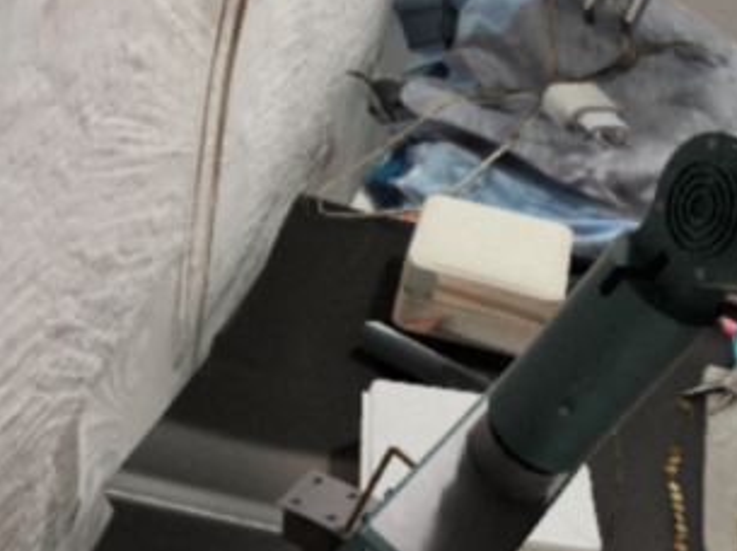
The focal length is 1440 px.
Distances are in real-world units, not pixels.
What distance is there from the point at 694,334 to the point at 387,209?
0.572 metres

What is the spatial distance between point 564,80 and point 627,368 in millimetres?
680

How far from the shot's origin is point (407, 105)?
1.055m

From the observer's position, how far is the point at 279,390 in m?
0.809

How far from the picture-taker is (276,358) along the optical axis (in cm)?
83.4

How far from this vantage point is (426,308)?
2.845 ft

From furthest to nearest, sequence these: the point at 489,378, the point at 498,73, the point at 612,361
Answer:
1. the point at 498,73
2. the point at 489,378
3. the point at 612,361

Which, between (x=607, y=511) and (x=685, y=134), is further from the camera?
(x=685, y=134)

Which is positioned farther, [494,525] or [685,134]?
[685,134]

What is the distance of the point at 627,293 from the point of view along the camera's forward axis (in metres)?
0.436

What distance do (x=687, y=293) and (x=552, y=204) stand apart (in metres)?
0.586

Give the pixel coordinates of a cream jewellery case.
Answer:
(501, 308)

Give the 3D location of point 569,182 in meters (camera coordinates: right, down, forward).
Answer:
(0.140, -0.065, 1.011)

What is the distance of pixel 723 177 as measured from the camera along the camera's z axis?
0.418m

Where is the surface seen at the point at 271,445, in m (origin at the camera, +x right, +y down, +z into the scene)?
(-0.052, 0.091, 0.767)

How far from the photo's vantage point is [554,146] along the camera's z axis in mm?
1033

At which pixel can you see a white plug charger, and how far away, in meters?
(590,105), 1.054 meters

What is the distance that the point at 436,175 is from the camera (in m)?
1.020

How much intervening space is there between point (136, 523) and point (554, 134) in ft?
1.589
